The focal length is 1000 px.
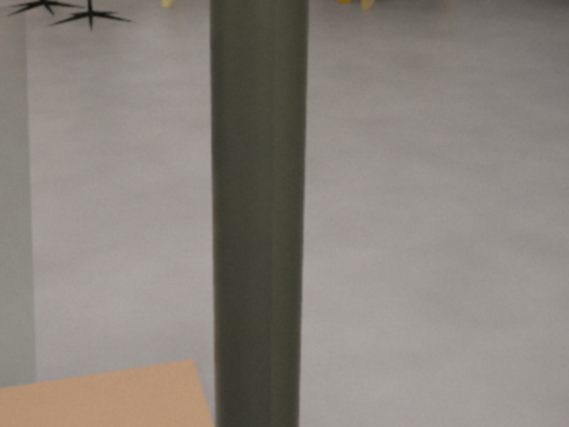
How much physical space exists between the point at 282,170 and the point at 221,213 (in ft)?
0.049

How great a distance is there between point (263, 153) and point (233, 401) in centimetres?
5.4

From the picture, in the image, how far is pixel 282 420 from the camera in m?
0.205

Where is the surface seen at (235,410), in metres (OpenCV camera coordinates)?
(-0.010, 0.040, 0.203)

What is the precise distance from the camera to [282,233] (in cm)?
18.9

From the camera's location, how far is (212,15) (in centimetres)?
17.7

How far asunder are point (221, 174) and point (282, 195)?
0.039 ft

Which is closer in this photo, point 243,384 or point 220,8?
point 220,8

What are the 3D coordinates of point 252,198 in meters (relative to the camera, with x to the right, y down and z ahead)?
(-0.006, -0.003, 0.184)

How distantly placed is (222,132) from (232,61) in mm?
14

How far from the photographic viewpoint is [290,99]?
0.180 m

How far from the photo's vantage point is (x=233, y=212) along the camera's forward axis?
0.613ft

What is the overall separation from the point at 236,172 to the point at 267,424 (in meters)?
0.054

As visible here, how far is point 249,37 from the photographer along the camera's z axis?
173 millimetres

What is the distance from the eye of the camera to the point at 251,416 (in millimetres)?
202

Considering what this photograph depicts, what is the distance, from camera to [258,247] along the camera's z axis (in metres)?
0.188

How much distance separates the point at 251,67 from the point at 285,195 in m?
0.026

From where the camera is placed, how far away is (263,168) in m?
0.182

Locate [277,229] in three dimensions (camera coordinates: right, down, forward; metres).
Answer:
(-0.001, 0.003, 0.188)

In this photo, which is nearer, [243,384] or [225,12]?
[225,12]
